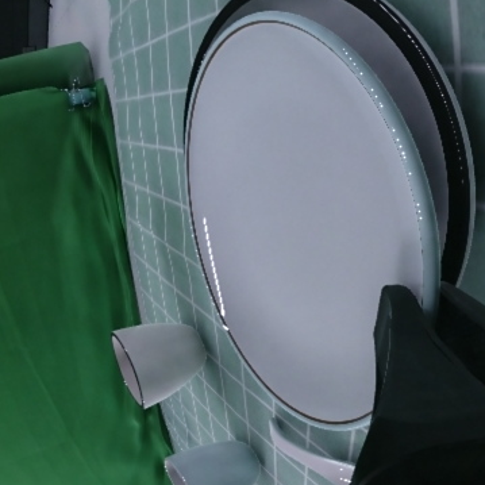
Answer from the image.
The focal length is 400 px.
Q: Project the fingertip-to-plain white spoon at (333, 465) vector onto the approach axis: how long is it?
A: Approx. 1.9 in
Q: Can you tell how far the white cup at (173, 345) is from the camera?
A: Approx. 12.9 in
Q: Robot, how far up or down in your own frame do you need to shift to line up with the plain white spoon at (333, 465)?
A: Down by 6.3 in
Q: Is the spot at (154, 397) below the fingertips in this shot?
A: Yes
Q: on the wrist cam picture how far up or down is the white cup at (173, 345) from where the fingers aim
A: Down by 6.2 in
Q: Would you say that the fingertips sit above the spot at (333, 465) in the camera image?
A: Yes
